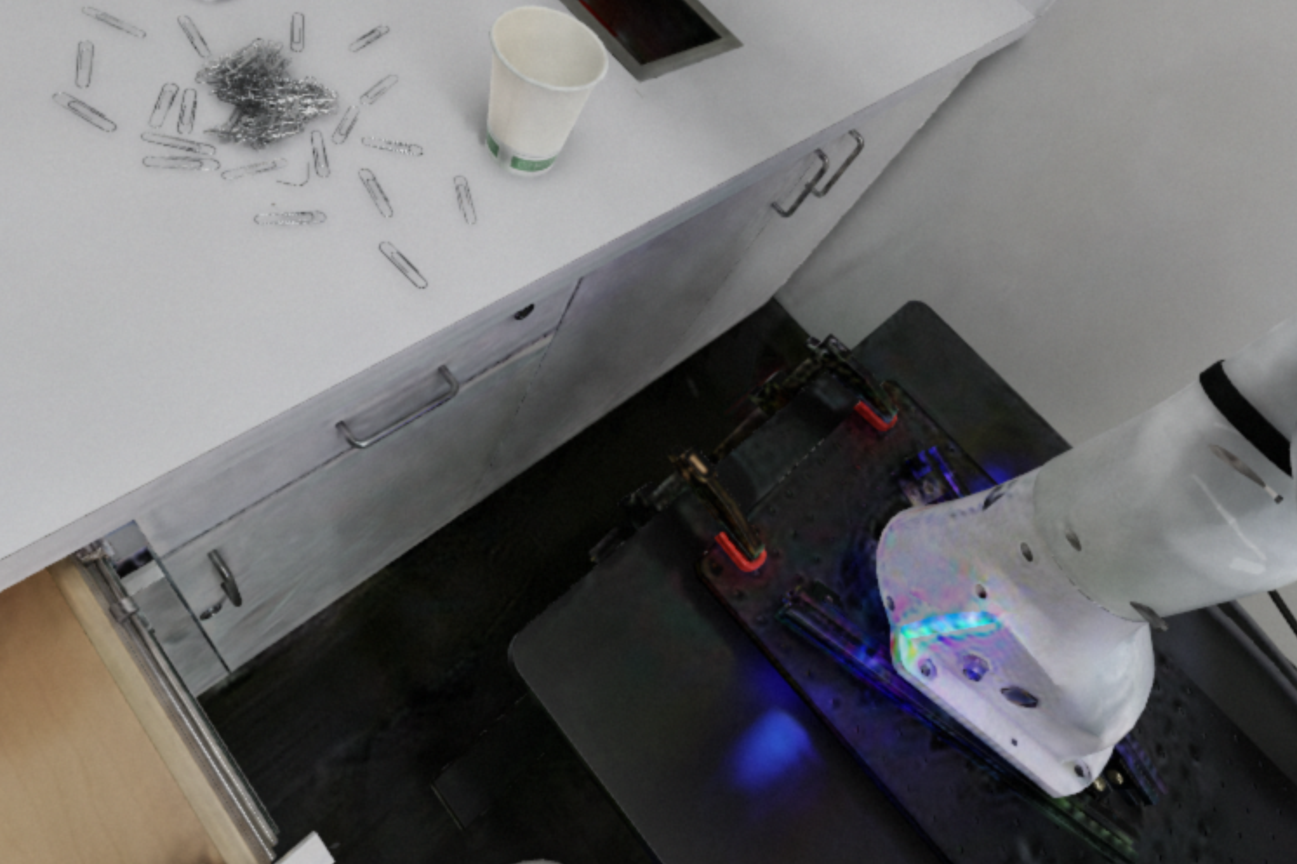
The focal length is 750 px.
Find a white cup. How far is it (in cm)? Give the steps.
Location: (546, 42)
Edges: (490, 90), (590, 93)
Size in the image = sqrt((590 - 490)^2 + (93 - 90)^2) = 100 px
Actual size ≈ 7.6 cm
Distance from the camera = focal length * actual size / size in the image = 750 * 7.6 / 100 = 57.0 cm
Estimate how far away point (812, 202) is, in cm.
117.1
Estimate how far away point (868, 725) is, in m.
0.55
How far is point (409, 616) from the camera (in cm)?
123.9
